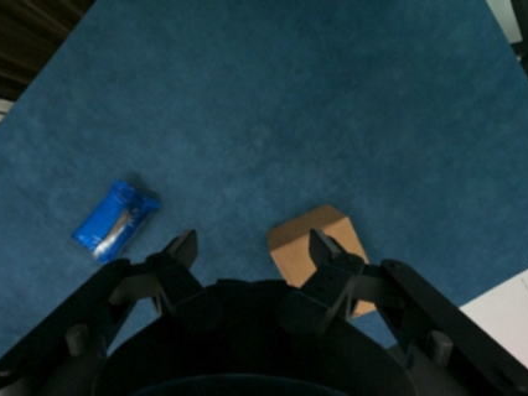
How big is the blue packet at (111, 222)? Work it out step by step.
Actual span ≈ 10.0 cm
Endpoints: (89, 249), (138, 191)
Apparent span = √((138 - 89)² + (249 - 191)²) = 76 px
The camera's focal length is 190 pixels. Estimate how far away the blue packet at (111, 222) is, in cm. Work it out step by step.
Distance = focal length · actual span / apparent span = 190 · 10.0 / 76 = 25.0 cm
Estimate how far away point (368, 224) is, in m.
0.253
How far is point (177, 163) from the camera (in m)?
0.250
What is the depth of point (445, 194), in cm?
24.0
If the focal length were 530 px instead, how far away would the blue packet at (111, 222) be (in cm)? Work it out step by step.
Distance = focal length · actual span / apparent span = 530 · 10.0 / 76 = 69.7 cm
